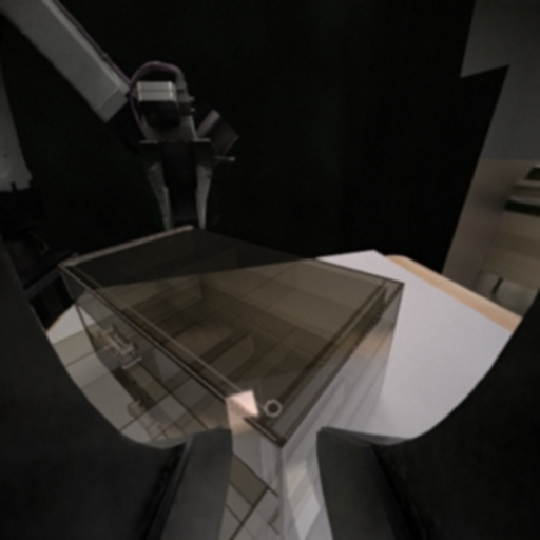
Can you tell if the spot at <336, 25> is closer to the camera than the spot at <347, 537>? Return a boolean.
false
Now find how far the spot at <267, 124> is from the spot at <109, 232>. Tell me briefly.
They're about 1.001 meters apart.
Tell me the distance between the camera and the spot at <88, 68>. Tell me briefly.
The spot at <88, 68> sits about 0.345 meters away.
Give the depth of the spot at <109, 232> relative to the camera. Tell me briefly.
The depth is 1.425 meters.
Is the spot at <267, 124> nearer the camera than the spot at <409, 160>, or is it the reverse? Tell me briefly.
The spot at <409, 160> is in front.
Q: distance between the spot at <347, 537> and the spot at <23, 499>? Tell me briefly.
Roughly 0.074 meters in a straight line.
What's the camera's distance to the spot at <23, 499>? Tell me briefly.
Approximately 0.021 meters.
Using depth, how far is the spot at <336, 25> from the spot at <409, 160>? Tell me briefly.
Straight line: 0.801 meters.
